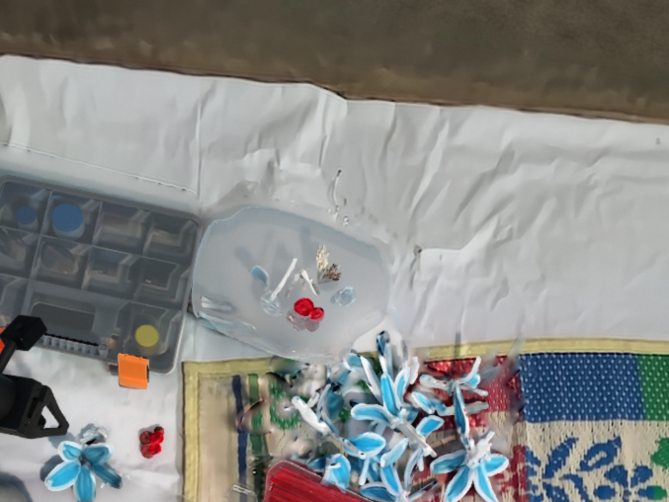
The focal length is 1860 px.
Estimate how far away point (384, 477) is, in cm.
242.0
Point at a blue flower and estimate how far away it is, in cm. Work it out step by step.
Pixel: (57, 475)
Opposite edges: (46, 487), (112, 455)
Size in the image = sqrt((112 - 46)**2 + (487 - 455)**2) = 73 px
True size ~ 9.3 cm
Distance = focal length * true size / size in the image = 1860 * 9.3 / 73 = 237.0 cm
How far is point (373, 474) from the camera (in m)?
2.45
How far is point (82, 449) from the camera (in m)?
2.44
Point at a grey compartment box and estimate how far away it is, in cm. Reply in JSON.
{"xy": [45, 241], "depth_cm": 254.1}
